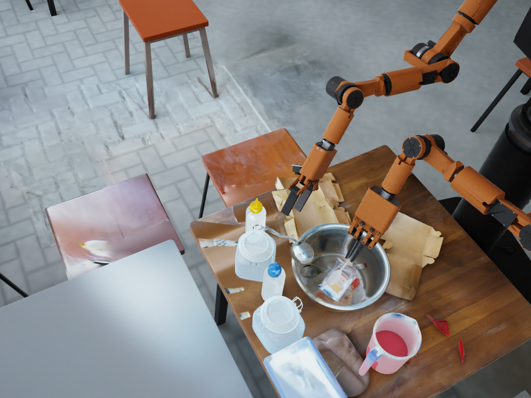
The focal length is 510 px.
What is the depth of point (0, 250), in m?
2.112
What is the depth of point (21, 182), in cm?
232.9
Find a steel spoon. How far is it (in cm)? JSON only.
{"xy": [313, 272], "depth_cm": 140.7}
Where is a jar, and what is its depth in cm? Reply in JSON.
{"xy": [270, 323], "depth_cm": 119.6}
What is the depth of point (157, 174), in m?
2.402
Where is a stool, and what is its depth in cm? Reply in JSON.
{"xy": [166, 22], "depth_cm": 235.9}
